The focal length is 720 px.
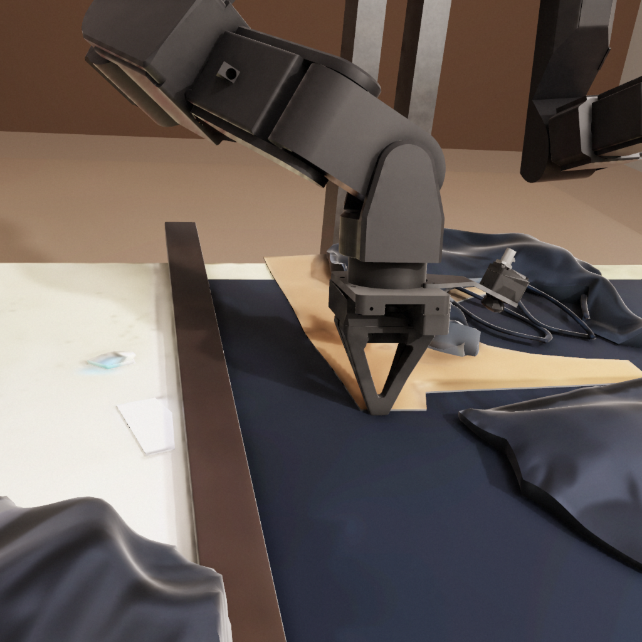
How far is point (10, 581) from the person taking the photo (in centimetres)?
23.1

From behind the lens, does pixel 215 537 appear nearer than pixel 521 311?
Yes

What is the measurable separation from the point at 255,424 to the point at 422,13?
0.725 metres

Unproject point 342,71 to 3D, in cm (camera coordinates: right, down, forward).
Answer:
(1.4, -16.1, 46.3)

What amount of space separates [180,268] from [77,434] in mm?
280

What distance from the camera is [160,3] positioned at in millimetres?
566

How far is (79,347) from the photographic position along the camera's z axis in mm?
594

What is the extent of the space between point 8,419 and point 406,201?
0.311 meters

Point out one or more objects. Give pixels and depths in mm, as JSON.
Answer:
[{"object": "small light blue scrap", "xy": [118, 358], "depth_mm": 567}, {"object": "white paper slip", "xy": [153, 435], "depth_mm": 490}, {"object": "long brown bar", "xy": [236, 542], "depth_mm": 393}]

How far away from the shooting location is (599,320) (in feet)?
2.359

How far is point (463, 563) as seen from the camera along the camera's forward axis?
40.9 centimetres

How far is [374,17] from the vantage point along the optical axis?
0.989m

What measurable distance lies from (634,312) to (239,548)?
1.801 ft

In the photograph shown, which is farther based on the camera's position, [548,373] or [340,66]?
[548,373]

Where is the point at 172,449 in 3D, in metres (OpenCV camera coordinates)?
(-0.099, 0.086, 0.479)

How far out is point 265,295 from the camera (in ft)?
2.359

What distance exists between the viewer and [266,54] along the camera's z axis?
1.660ft

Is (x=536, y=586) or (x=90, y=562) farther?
(x=536, y=586)
